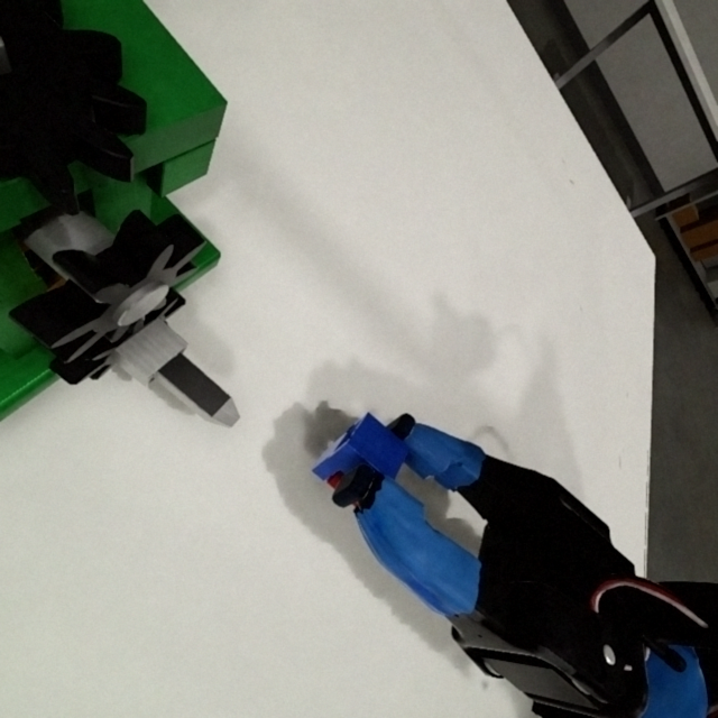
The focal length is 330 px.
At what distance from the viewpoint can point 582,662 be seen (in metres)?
0.093

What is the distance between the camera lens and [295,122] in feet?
0.654

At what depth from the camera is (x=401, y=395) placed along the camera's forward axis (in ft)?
0.653

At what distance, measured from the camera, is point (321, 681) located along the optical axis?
0.141m

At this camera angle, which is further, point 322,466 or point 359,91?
point 359,91

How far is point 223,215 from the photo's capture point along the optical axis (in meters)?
0.162

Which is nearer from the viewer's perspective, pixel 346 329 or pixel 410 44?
pixel 346 329

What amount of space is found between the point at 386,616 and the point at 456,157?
1.097 ft

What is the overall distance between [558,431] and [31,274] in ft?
1.092

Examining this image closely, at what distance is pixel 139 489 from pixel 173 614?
4.6 centimetres

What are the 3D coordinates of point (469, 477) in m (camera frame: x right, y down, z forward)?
(0.043, 0.046, 0.129)

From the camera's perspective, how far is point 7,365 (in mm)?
99

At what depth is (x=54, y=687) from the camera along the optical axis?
0.329 feet

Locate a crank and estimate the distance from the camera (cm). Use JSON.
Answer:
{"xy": [376, 449], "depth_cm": 11.9}

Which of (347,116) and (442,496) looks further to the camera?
(347,116)

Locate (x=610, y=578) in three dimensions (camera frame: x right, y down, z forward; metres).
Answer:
(0.082, 0.071, 0.108)

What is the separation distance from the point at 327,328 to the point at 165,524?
0.363ft

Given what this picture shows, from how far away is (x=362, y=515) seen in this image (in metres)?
0.108
